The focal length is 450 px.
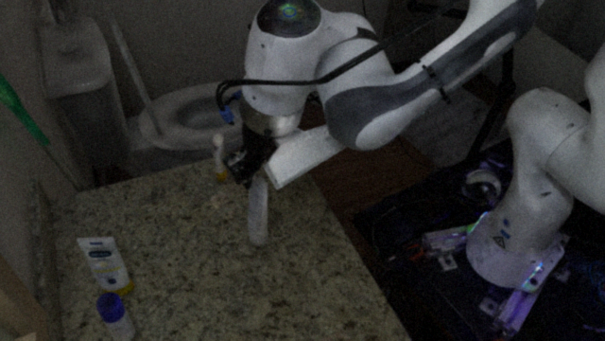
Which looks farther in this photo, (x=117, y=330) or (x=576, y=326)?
(x=576, y=326)

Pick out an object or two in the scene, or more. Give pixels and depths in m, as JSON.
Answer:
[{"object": "toilet lid", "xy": [145, 99], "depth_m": 1.470}, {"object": "lotion bottle", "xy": [123, 329], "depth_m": 0.729}, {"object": "white tube", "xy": [94, 248], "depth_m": 0.731}]

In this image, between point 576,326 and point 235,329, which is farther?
point 576,326

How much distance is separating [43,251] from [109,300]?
0.656 feet

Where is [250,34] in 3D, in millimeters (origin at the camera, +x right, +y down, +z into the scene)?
(-59, -154, 514)

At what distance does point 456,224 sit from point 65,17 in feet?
4.62

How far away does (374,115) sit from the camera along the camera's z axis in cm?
49.9

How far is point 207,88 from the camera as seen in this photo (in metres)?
1.95

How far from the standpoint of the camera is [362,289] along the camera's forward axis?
0.86 meters

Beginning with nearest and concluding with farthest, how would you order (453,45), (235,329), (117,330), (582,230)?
(453,45), (117,330), (235,329), (582,230)

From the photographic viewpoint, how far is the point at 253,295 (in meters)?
0.84

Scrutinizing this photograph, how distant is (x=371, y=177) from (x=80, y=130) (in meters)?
1.31

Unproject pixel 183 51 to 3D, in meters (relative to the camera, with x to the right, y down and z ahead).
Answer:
(-0.557, -0.557, 2.125)

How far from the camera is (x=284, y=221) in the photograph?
3.148 feet

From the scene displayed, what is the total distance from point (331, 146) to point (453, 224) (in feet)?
1.96

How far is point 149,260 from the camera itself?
87.6 cm

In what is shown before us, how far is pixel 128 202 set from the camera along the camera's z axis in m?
0.97

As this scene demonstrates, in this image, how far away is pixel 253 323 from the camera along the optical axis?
2.629 ft
